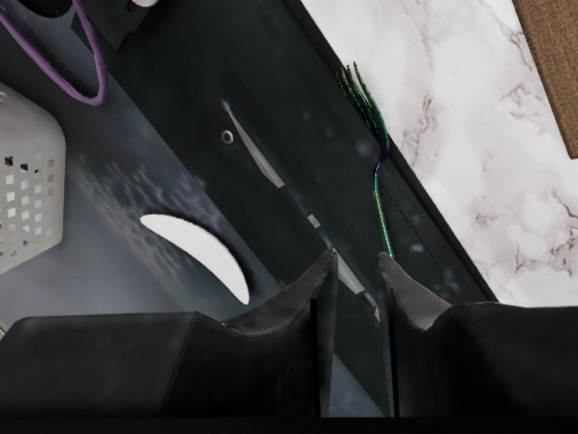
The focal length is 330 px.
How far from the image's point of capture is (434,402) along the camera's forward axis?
0.050 meters

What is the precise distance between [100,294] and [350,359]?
0.907 feet

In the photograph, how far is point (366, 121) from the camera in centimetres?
20.8

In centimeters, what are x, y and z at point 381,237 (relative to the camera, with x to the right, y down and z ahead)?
(6.9, 1.5, 22.4)

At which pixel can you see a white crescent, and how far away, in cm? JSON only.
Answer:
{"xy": [169, 225], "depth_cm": 29.6}

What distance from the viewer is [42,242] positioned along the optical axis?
1.222 ft

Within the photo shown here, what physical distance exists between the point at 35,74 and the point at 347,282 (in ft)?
0.985

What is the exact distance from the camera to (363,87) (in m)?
0.191

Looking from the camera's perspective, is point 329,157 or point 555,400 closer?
point 555,400

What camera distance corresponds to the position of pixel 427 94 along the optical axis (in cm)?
18.2

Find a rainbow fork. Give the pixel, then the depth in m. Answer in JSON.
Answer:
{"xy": [383, 132], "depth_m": 0.198}

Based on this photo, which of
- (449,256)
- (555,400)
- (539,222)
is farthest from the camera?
(449,256)

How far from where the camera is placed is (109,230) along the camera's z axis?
0.355 meters

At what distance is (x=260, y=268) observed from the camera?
28.5 cm

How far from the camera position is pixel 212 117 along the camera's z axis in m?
0.257

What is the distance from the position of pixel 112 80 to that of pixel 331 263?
0.244 m

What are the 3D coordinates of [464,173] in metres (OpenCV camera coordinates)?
(0.109, -0.026, 0.184)

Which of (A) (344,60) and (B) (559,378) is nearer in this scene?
(B) (559,378)

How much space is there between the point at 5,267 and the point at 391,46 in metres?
0.369
